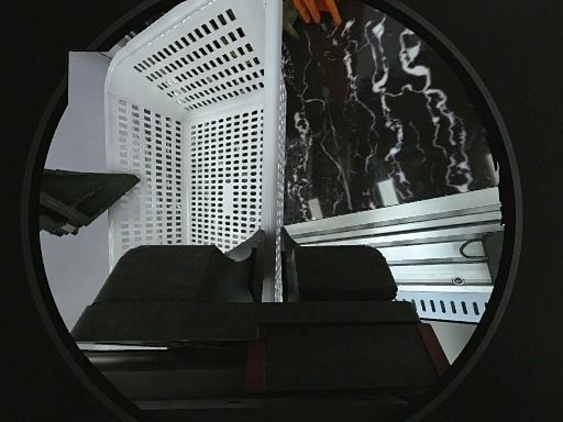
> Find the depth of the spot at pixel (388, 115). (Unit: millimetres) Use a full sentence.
The spot at pixel (388, 115) is at a depth of 252 mm.
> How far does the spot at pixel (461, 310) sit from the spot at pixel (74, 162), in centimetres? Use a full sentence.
The estimated distance from the spot at pixel (461, 310) to the spot at pixel (74, 162) is 89.9 cm.
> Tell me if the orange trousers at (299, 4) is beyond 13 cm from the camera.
yes
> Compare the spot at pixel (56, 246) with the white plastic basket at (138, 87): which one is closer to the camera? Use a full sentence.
In the comparison between the spot at pixel (56, 246) and the white plastic basket at (138, 87), the closer to the camera is the white plastic basket at (138, 87).
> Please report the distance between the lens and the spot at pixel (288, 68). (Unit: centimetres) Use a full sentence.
The spot at pixel (288, 68) sits 32.0 cm from the camera.
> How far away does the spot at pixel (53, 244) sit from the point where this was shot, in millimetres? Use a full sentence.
The camera sees the spot at pixel (53, 244) at a depth of 416 mm.
